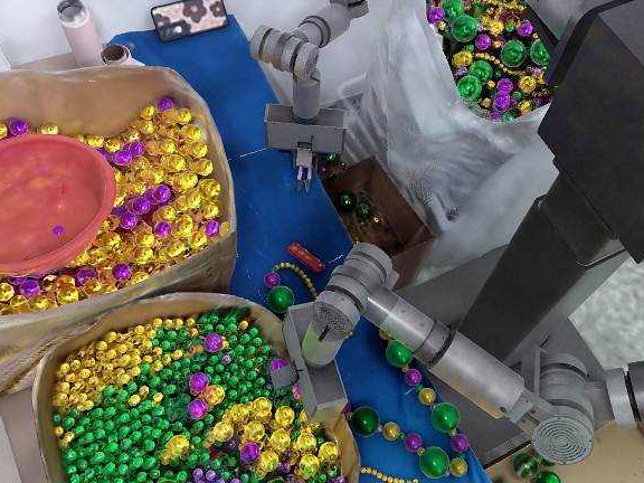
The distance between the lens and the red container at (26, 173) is 1.16 m.
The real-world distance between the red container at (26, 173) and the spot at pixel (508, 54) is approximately 0.91 m.
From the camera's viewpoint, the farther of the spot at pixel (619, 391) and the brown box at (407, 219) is the brown box at (407, 219).
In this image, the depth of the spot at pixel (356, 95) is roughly 2.06 m.
